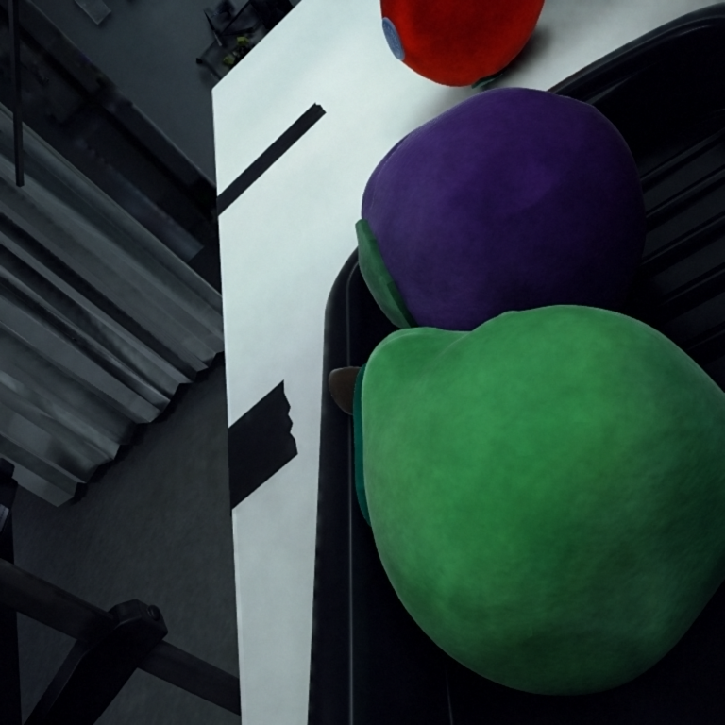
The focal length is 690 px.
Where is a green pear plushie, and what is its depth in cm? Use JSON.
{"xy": [499, 489], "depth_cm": 9.5}
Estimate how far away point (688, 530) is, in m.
0.099
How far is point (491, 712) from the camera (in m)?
0.134
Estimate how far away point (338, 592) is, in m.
0.139
